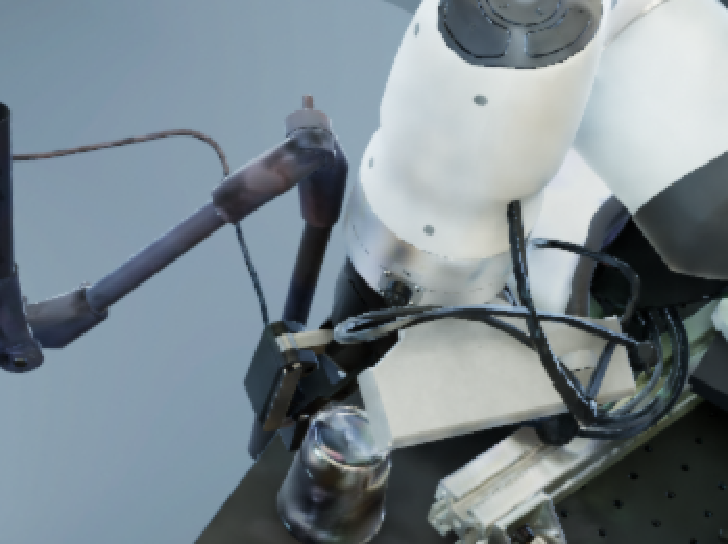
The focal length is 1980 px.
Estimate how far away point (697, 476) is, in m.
1.230
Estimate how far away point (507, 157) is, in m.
0.855
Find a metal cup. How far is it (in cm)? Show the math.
Pixel: (338, 513)
Opposite edges: (294, 457), (385, 500)
Size in pixels = √((385 − 294)² + (500 − 457)²) = 101 px
Real size ≈ 5.9 cm
Depth = focal length × real size / size in pixels = 1980 × 5.9 / 101 = 115.7 cm
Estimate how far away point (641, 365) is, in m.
0.973
